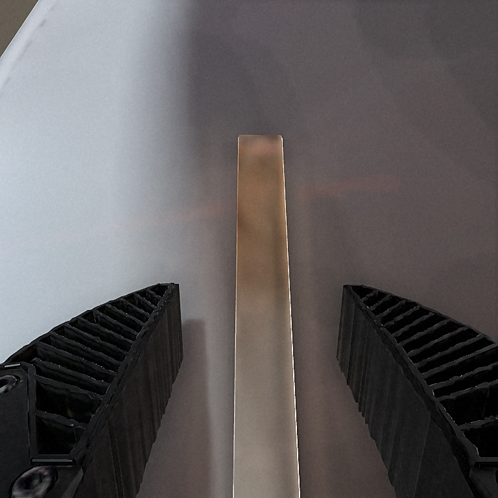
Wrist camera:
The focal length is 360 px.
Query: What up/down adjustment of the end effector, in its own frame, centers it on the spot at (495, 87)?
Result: 7.5 cm up
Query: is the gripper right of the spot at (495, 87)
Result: Nope
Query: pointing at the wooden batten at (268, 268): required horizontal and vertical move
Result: 0.3 cm to the right / 1.2 cm up
